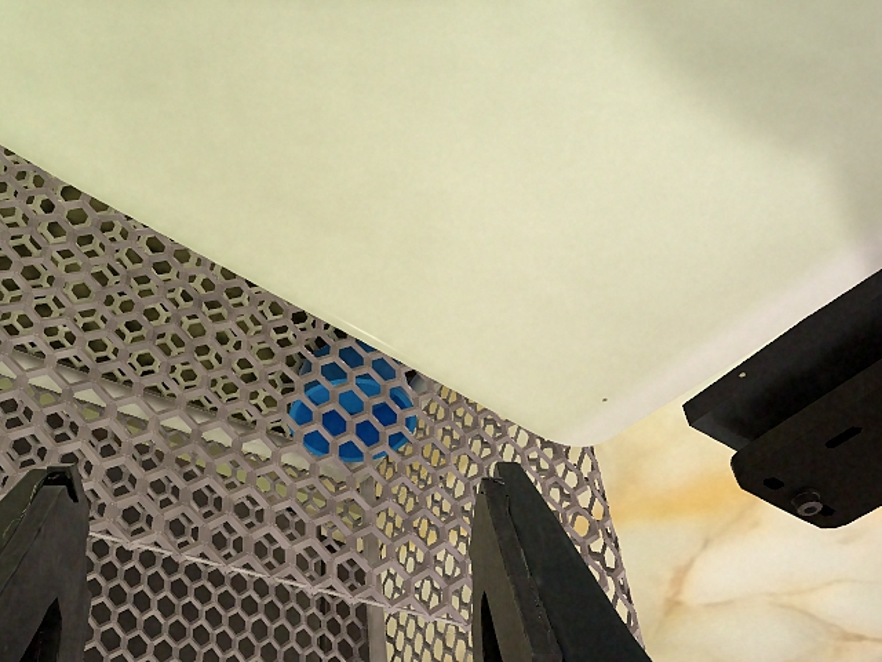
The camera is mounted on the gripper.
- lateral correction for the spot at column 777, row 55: right
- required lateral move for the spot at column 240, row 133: left
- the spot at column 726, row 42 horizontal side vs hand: right
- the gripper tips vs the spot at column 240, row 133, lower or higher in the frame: lower
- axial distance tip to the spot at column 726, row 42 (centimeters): 13.0
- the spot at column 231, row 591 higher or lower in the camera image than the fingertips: lower
